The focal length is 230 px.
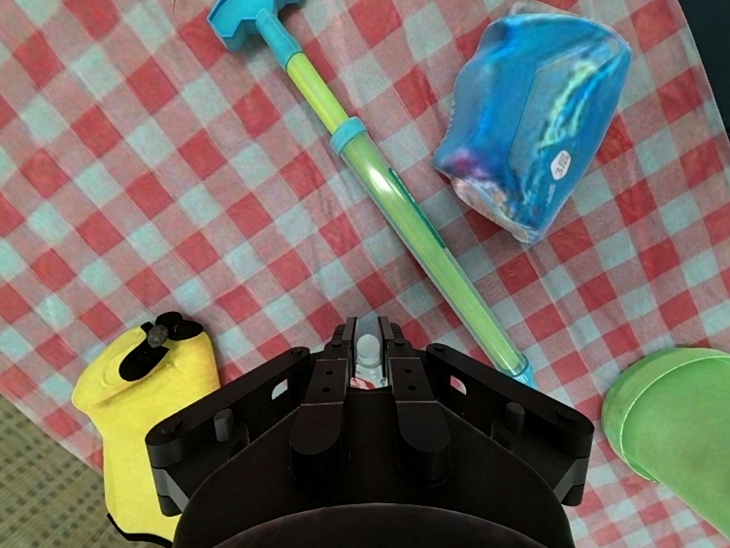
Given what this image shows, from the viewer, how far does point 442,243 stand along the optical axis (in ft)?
0.615

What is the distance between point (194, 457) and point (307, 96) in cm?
21.1

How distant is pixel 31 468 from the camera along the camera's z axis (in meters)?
0.385

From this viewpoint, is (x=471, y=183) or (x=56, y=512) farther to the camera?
(x=56, y=512)

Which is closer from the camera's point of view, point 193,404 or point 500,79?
point 193,404

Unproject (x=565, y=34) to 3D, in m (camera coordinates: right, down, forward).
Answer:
(0.125, -0.148, 0.141)

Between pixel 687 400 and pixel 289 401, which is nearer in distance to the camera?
pixel 289 401

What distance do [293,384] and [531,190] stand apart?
0.617ft

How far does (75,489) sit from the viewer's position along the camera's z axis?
40.8 cm

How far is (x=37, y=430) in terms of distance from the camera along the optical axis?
411 millimetres

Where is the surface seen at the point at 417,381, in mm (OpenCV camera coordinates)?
(18, 37, 77)

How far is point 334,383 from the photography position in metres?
0.077

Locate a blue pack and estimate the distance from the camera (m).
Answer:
[564,91], 0.147 m

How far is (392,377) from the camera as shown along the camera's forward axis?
0.260ft

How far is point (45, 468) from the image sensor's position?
396 mm

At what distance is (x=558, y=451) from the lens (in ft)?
0.211

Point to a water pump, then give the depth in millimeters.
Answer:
(425, 245), 183 millimeters

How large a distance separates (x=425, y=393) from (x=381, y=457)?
2.2cm

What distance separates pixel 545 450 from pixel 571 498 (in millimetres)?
16
